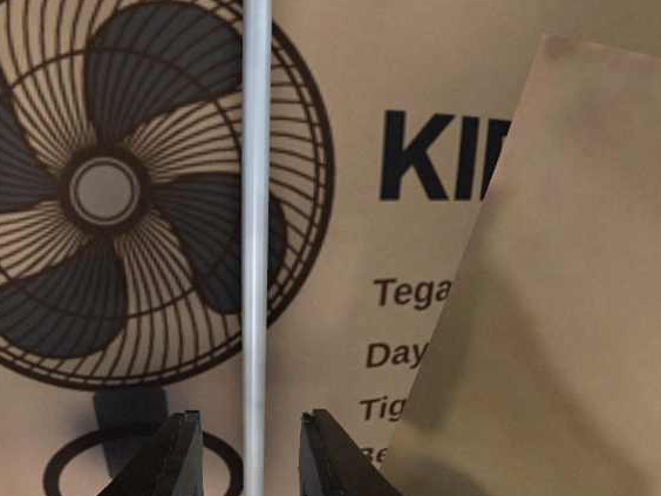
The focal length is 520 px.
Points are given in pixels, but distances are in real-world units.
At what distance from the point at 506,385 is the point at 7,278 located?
131 mm

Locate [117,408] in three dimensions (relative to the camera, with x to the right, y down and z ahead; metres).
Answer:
(-0.068, 0.051, 0.153)

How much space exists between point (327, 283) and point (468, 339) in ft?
0.22

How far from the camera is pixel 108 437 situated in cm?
15.5

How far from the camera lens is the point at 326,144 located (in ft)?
0.48

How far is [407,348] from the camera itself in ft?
0.60

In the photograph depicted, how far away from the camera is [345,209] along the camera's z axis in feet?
0.51

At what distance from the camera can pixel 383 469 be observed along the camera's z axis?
0.11 m

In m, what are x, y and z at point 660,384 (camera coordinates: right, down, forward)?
(0.062, 0.023, 0.083)

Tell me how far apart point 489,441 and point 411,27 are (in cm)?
11.3

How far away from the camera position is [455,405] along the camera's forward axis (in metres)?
0.10

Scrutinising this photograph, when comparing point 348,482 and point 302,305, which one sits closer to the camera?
point 348,482

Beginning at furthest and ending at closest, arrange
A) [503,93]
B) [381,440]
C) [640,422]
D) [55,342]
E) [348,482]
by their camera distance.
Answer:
[381,440] > [503,93] > [55,342] > [640,422] > [348,482]

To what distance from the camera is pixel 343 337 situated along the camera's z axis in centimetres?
17.1

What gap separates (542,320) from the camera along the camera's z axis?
9.5cm

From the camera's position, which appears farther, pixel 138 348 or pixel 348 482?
pixel 138 348

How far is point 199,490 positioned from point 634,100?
0.11 meters
